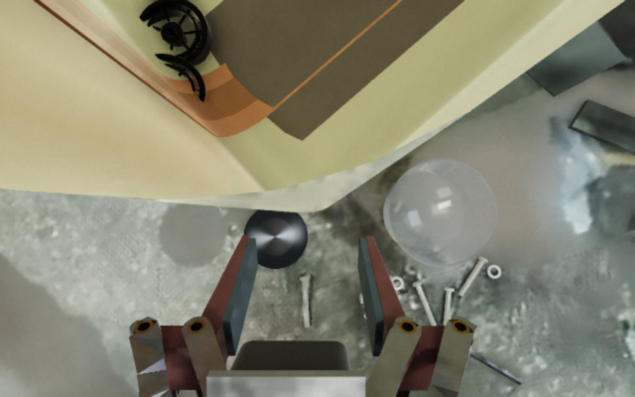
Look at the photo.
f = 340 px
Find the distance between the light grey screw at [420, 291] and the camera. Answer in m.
around 0.246 m
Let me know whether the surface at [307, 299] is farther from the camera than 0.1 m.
yes
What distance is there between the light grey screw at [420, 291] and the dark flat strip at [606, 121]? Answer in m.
around 0.185 m
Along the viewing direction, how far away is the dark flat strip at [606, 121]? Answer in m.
around 0.252 m
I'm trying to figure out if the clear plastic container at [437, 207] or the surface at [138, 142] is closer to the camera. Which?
the surface at [138, 142]
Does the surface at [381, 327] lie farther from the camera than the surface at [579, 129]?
no
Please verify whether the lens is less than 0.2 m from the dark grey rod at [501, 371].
no
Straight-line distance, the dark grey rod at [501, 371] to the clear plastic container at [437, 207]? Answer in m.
around 0.124 m
